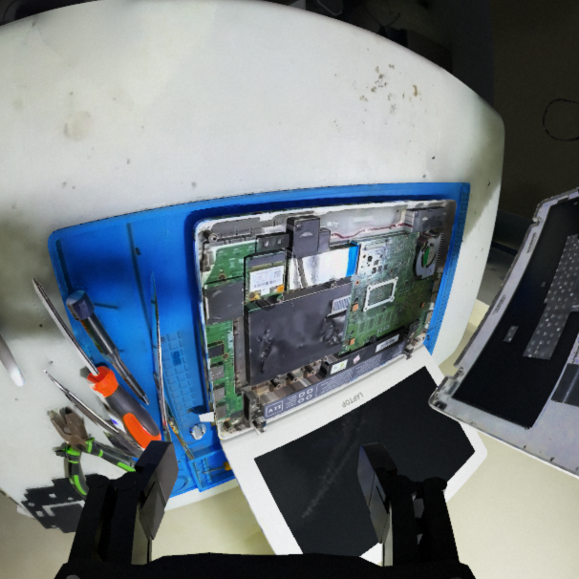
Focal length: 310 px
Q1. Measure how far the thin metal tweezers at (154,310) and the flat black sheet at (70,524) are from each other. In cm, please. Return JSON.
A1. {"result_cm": 29.4}

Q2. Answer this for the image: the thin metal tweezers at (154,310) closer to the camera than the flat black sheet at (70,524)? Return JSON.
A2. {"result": true}

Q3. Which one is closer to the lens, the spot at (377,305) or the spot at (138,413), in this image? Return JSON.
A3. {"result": "spot at (138,413)"}

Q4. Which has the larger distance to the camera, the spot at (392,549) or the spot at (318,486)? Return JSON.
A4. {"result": "spot at (318,486)"}

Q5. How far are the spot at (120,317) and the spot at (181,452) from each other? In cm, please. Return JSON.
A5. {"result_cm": 15.9}

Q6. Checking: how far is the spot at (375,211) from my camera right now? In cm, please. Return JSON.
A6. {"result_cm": 26.5}

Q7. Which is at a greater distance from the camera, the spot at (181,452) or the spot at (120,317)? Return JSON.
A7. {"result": "spot at (181,452)"}

